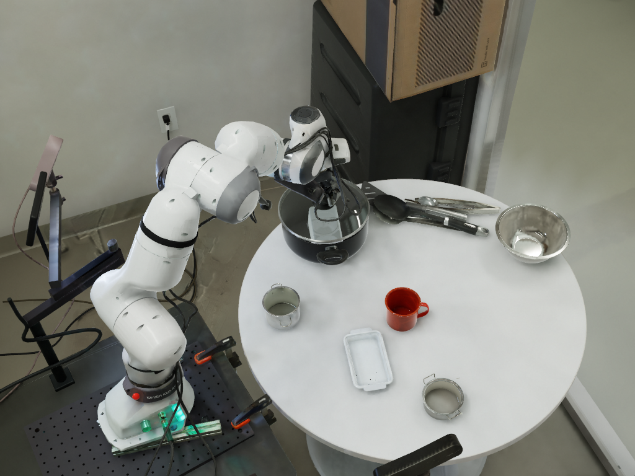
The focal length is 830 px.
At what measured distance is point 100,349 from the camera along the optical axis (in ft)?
6.884

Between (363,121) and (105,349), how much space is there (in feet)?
3.649

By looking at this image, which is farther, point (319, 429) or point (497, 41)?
point (497, 41)

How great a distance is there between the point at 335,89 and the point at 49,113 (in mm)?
1006

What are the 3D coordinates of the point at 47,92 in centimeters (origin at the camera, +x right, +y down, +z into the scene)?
(-92.6, -50.1, 284.0)

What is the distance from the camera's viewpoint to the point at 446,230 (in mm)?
2353

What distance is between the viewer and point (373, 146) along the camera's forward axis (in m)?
2.678

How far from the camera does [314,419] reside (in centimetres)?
197.8

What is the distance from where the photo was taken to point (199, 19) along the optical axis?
9.376 feet

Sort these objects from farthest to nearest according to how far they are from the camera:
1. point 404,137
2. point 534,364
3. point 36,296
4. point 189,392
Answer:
point 36,296
point 404,137
point 534,364
point 189,392

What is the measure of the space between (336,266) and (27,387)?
0.853 metres

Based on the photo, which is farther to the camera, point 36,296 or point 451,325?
point 36,296

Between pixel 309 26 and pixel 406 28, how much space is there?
0.885 meters

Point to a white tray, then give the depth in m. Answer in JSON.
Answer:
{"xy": [370, 374], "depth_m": 2.051}

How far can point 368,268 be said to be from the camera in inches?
89.47

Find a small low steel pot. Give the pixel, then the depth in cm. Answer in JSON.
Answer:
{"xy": [440, 403], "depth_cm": 199.4}

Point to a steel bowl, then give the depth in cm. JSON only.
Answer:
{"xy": [533, 238], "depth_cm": 232.3}

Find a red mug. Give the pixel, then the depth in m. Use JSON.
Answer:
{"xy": [406, 303], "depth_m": 2.162}

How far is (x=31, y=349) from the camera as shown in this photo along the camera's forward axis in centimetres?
300.3

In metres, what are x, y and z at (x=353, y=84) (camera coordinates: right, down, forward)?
(0.114, -0.493, 2.657)

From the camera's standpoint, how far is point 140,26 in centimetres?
279.3
